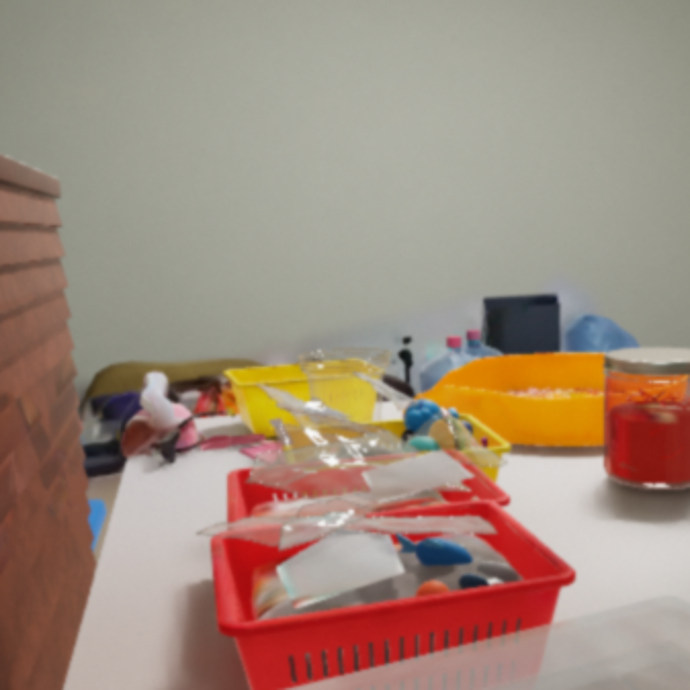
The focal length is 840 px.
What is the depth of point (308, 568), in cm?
36.6
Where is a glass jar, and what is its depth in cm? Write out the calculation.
Pixel: (645, 430)
Edge pixels: (654, 489), (657, 376)
Span in pixels = sqrt((657 - 654)**2 + (489 - 376)**2) = 113 px
True span ~ 8.8 cm
Depth = focal length * true span / span in pixels = 840 * 8.8 / 113 = 65.4 cm
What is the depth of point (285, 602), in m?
0.37
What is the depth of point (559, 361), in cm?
102.7
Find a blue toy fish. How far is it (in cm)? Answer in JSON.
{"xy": [433, 553], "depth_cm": 38.3}
